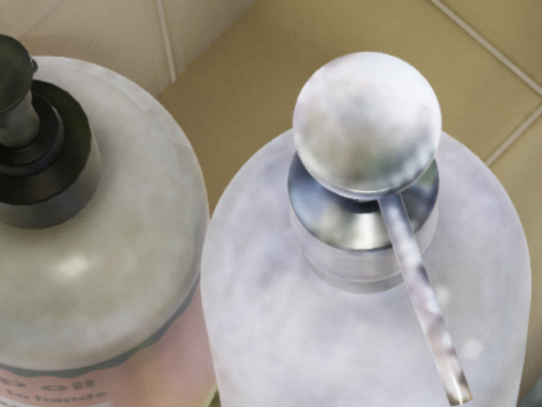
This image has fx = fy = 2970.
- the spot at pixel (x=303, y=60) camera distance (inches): 30.2
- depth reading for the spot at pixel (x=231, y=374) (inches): 24.3
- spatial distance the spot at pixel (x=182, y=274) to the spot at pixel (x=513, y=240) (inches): 2.8
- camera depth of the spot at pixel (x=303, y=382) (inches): 23.6
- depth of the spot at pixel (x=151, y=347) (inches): 25.4
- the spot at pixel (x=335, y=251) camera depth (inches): 22.5
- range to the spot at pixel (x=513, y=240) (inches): 24.0
